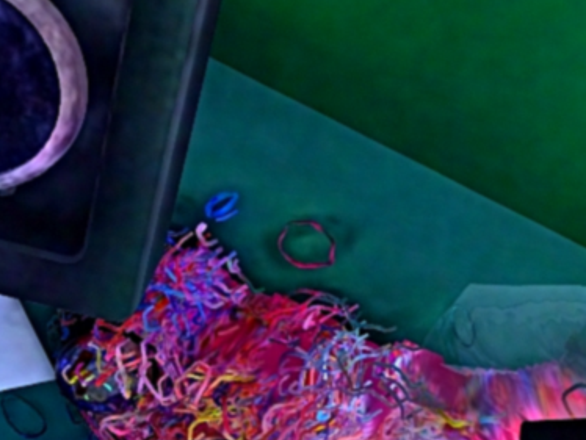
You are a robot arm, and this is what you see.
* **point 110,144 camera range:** 0.139 m.
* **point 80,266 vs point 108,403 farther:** Point 108,403.
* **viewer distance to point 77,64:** 0.138 m.
